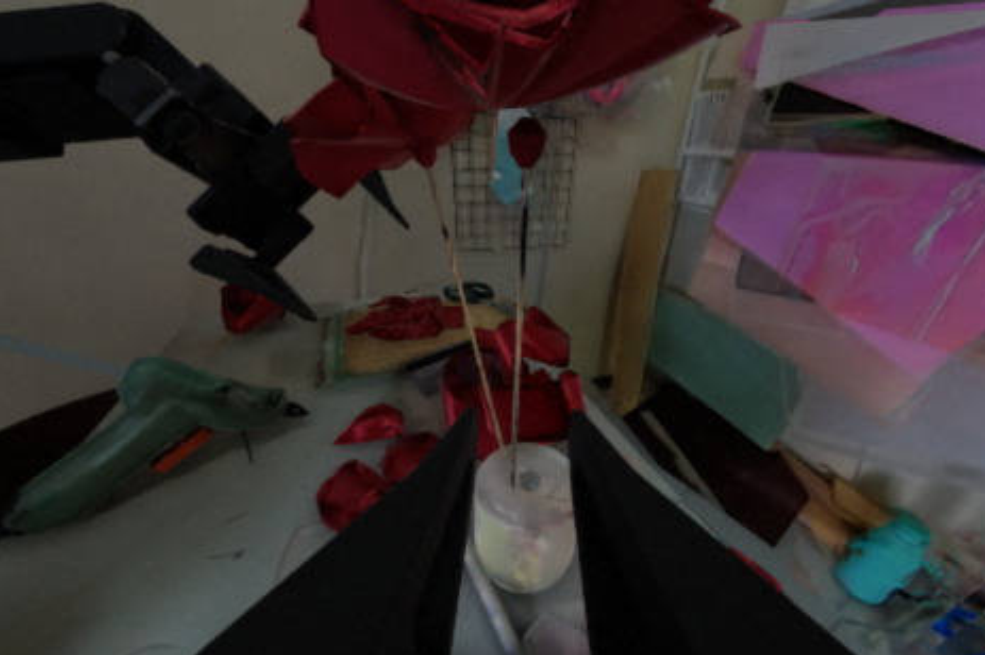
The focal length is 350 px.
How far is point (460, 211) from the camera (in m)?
0.988
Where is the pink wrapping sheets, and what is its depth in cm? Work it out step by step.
Location: (935, 266)
Endpoints: (882, 350), (897, 160)
Size in pixels = sqrt((897 - 882)^2 + (350 - 160)^2) = 191 px
Actual size: about 34.5 cm
Distance = focal length * actual size / size in pixels = 350 * 34.5 / 191 = 63.2 cm
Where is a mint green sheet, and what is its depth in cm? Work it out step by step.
Location: (705, 356)
Endpoints: (655, 328), (785, 412)
Size in pixels = sqrt((785 - 655)^2 + (412 - 328)^2) = 155 px
Actual size: about 47.4 cm
Distance = focal length * actual size / size in pixels = 350 * 47.4 / 155 = 107.0 cm
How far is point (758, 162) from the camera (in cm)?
85.3
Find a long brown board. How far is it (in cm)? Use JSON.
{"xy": [649, 203], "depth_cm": 106.2}
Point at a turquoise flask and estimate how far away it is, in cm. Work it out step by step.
Location: (879, 575)
Endpoints: (846, 591), (922, 553)
Size in pixels = sqrt((922 - 846)^2 + (591 - 553)^2) = 85 px
Actual size: about 19.5 cm
Distance = focal length * actual size / size in pixels = 350 * 19.5 / 85 = 80.3 cm
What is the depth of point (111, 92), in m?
0.173
